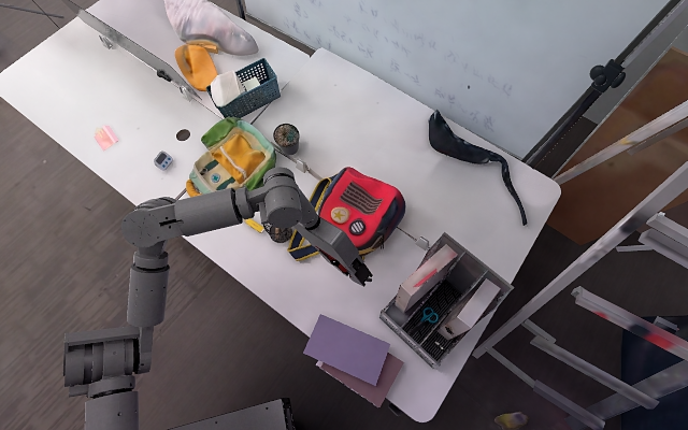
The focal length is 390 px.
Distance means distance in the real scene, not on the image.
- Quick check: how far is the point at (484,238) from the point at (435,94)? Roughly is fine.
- 2 ft
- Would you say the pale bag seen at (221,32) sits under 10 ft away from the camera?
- Yes
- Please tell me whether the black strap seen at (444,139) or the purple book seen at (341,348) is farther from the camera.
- The black strap
